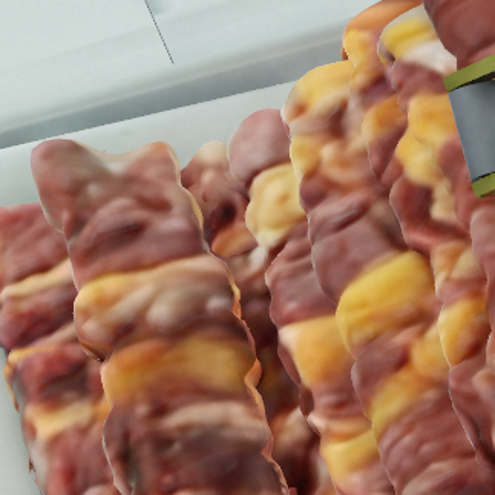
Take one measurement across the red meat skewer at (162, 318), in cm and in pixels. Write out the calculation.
Real span ≈ 5.3 cm
Endpoints: (79, 340), (240, 298)
Span in pixels = sqrt((240 - 79)^2 + (340 - 298)^2) = 166 px
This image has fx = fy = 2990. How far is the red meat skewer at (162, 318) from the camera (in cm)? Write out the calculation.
Depth = focal length * real span / span in pixels = 2990 * 5.3 / 166 = 95.5 cm
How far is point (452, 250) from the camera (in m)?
0.915
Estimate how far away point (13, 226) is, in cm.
101.6
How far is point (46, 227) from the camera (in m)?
1.010
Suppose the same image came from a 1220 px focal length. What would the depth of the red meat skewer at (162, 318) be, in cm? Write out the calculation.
Depth = focal length * real span / span in pixels = 1220 * 5.3 / 166 = 39.0 cm
